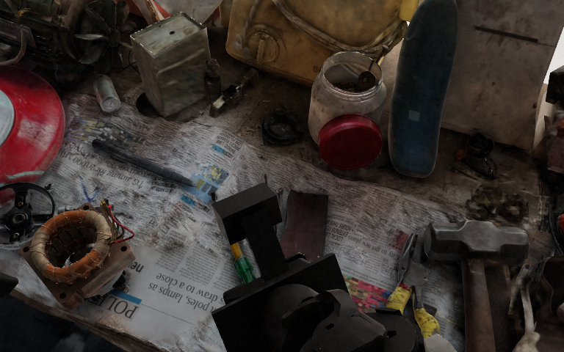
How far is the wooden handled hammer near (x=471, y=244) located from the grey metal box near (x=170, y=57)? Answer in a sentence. The distance is about 410 mm.
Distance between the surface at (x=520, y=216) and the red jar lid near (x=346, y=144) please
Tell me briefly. About 230 mm, straight-line.
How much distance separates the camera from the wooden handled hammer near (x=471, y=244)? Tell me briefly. Approximately 487 mm.
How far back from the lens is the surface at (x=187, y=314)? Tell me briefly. Depth: 474 mm.
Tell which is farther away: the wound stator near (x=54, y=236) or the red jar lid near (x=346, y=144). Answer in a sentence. It's the red jar lid.
